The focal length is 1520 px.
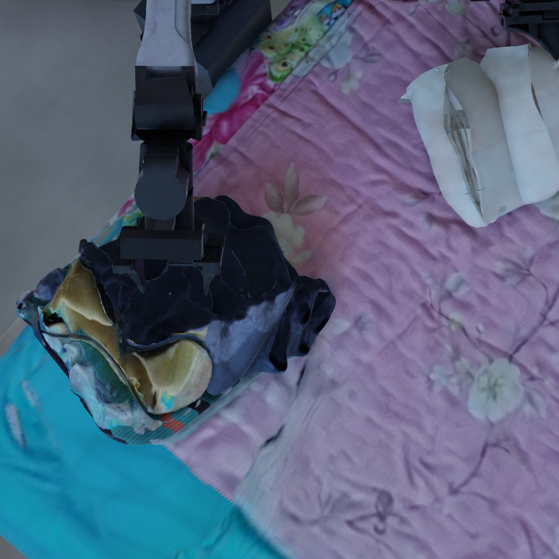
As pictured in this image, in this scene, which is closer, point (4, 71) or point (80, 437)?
point (80, 437)

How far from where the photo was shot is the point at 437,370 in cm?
212.1

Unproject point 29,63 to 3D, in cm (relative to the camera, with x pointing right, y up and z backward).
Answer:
(-44.5, 38.4, -270.5)

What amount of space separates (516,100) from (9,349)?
793 mm

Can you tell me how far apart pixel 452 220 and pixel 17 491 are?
715 mm

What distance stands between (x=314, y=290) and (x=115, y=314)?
0.28 metres

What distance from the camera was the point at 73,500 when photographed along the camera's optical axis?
6.899 ft

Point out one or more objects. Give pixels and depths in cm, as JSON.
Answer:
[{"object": "cream garment", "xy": [476, 126], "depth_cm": 204.4}, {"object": "yellow garment", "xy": [159, 383], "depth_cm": 194.3}]

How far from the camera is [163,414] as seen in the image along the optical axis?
1.96 meters

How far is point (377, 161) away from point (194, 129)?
50.7 centimetres

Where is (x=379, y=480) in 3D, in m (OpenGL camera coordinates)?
(0.139, -0.279, -2.110)

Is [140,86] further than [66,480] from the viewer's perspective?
No

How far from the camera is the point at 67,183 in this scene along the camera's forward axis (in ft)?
8.79

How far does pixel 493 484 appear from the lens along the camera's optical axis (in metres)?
2.10

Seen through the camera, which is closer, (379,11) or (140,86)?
(140,86)

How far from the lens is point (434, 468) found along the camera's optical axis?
2106 mm

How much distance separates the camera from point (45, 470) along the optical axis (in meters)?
2.11

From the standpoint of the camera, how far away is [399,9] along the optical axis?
2181 mm
